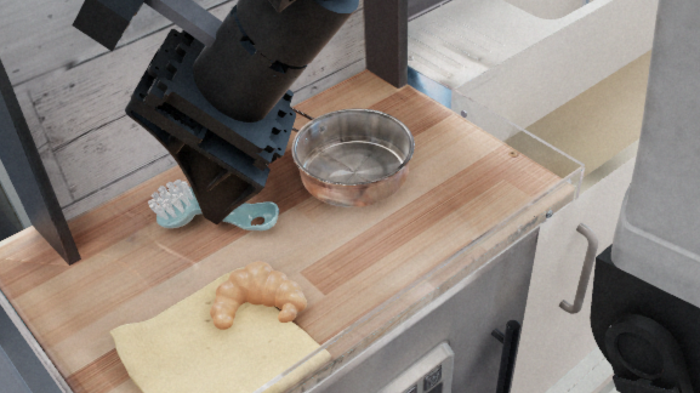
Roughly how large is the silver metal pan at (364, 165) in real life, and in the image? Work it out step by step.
Actual size ≈ 9.3 cm
Edge pixels: (292, 156), (410, 158)
Size in pixels = √((410 − 292)² + (158 − 156)²) = 118 px
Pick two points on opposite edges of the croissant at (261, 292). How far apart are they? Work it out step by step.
Actual size ≈ 5.8 cm
Edge pixels: (214, 298), (300, 288)
Size in pixels = √((300 − 214)² + (298 − 288)²) = 87 px
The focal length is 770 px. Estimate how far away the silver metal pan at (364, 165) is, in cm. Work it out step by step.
Distance from the camera = focal length × actual size ÷ size in pixels = 770 × 9.3 ÷ 118 = 60.7 cm
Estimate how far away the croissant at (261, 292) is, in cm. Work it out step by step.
Distance from the camera = focal length × actual size ÷ size in pixels = 770 × 5.8 ÷ 87 = 51.3 cm
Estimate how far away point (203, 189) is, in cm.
55.0
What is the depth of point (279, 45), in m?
0.45
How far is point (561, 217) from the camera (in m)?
0.72
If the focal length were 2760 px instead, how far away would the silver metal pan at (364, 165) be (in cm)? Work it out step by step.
Distance from the camera = focal length × actual size ÷ size in pixels = 2760 × 9.3 ÷ 118 = 217.5 cm
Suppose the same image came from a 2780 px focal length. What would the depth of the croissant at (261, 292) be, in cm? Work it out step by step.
Distance from the camera = focal length × actual size ÷ size in pixels = 2780 × 5.8 ÷ 87 = 185.3 cm
